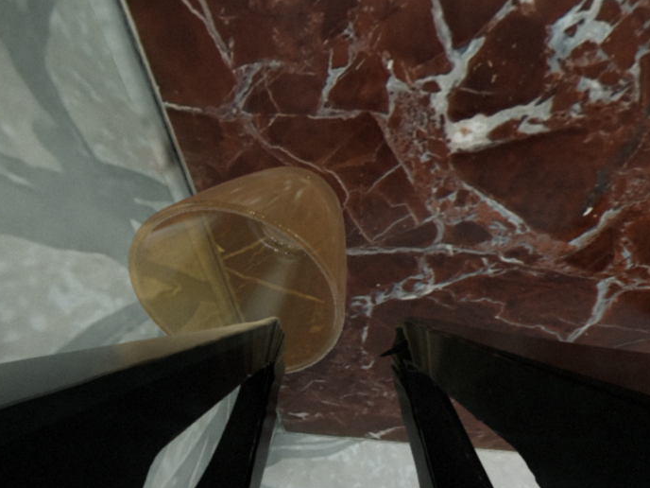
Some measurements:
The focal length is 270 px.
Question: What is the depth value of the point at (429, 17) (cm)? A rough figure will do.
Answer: about 12cm

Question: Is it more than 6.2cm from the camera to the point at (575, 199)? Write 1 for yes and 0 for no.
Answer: 1

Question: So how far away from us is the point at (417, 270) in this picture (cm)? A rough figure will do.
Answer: about 19cm

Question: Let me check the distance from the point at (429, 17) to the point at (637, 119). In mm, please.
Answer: about 115mm

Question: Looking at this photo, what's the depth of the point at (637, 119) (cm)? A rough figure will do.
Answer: about 13cm

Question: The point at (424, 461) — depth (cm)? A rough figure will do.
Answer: about 6cm

